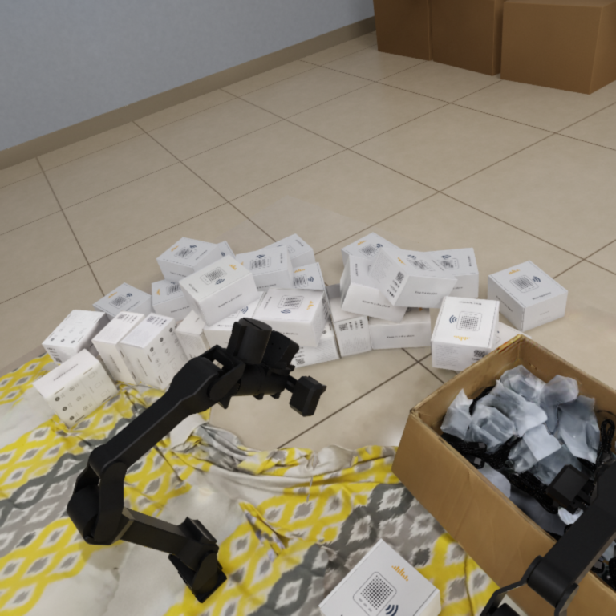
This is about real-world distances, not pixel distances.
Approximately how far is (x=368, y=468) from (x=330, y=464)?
3.26 inches

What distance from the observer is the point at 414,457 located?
1.033 m

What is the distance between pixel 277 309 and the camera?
1379 mm

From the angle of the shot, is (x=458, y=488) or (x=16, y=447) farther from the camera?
(x=16, y=447)

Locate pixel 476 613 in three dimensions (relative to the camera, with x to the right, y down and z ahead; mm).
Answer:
(289, 526, 911)

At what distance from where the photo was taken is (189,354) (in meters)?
1.511

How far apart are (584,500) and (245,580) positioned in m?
0.630

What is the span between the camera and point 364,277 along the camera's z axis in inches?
51.99

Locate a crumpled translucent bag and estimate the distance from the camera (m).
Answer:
[508, 401], 1.089 m

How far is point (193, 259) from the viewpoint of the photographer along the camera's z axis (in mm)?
1645

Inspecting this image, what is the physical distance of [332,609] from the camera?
88.2 cm

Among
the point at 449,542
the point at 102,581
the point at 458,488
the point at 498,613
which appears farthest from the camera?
the point at 102,581

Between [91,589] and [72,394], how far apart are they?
1.663 ft

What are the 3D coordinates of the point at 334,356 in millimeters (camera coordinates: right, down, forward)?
(73, 131, 1435)

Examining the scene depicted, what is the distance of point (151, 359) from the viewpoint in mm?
1413

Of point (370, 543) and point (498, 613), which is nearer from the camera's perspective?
point (498, 613)

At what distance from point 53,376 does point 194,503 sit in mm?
544

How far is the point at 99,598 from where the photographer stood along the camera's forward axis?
3.477 feet

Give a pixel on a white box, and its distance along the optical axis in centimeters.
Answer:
[524,291], 138.1 centimeters
